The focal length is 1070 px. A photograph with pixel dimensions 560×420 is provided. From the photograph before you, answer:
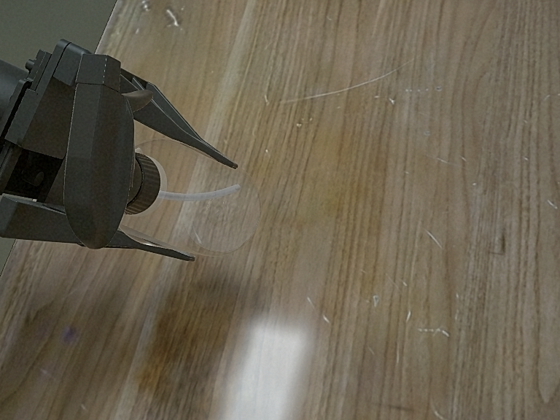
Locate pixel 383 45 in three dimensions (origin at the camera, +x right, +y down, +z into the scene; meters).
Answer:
(0.082, -0.129, 0.842)

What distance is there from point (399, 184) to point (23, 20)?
1.528m

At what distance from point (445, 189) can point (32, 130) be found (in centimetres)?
31.5

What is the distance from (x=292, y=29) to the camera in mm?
856

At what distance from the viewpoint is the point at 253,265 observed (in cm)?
72.4

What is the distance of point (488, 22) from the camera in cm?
85.4

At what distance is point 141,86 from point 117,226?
0.129m

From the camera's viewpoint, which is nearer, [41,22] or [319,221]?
[319,221]

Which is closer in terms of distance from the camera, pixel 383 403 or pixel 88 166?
pixel 88 166

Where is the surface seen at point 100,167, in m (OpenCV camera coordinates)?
(-0.086, -0.020, 0.511)

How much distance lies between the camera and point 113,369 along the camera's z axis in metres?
0.681

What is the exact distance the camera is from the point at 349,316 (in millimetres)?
698

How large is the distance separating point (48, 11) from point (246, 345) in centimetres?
158.8

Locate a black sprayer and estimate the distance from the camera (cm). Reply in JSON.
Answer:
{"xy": [98, 139], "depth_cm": 50.8}

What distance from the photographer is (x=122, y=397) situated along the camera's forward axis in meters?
0.669

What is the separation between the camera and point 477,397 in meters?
0.662

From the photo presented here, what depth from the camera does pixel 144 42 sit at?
2.797 feet

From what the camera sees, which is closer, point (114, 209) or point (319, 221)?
point (114, 209)
